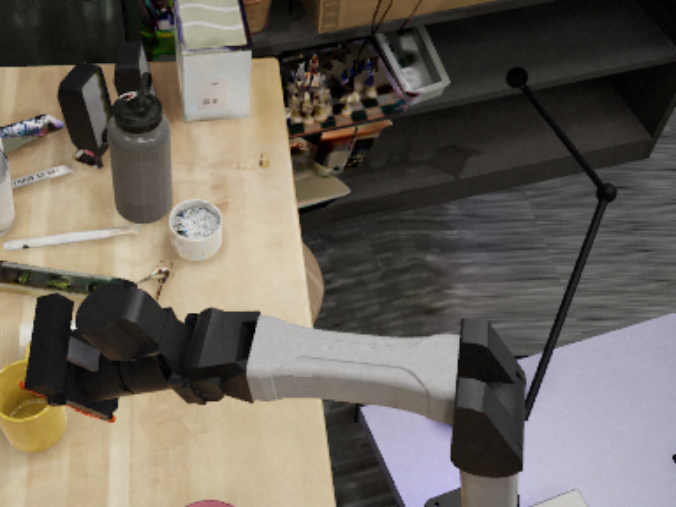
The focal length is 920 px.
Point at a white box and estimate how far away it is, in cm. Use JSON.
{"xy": [222, 76], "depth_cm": 150.1}
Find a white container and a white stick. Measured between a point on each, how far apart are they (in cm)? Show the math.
White container: at (198, 240), depth ≈ 135.1 cm
White stick: at (51, 240), depth ≈ 141.0 cm
Difference across the image ≈ 22.5 cm
Depth difference = 141.0 - 135.1 = 5.9 cm
Distance = √(difference across the image² + depth difference²) = √(22.5² + 5.9²) = 23.3 cm
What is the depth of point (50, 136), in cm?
155.7
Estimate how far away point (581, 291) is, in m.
2.54
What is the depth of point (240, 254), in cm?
140.6
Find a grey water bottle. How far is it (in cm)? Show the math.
Location: (136, 164)
Edges: (111, 170), (172, 168)
Size in the image = √((172 - 111)² + (170 - 168)²) = 61 px
Real size ≈ 9.0 cm
Distance from the camera = focal length · real size / size in the image = 920 · 9.0 / 61 = 135.7 cm
